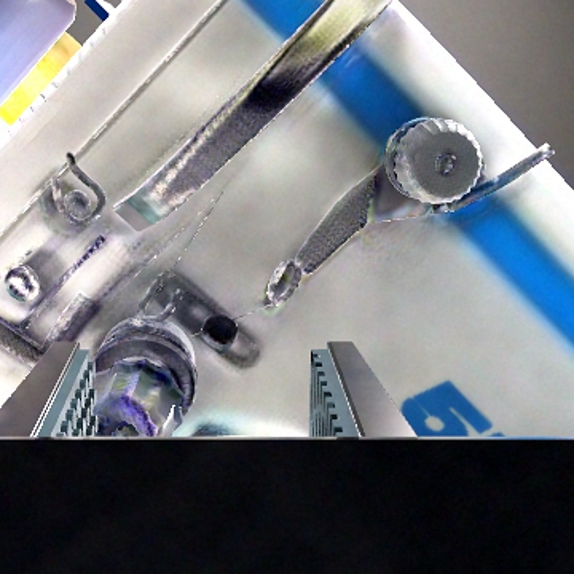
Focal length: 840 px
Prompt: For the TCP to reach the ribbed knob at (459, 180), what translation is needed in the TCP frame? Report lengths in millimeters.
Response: right: 52 mm, then up: 37 mm, then forward: 30 mm

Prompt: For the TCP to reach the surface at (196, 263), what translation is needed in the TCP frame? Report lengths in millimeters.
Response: left: 3 mm, then up: 12 mm, then forward: 57 mm

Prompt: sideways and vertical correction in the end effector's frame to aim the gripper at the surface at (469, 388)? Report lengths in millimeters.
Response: right: 64 mm, then down: 17 mm

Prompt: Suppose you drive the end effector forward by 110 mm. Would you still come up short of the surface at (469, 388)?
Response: no

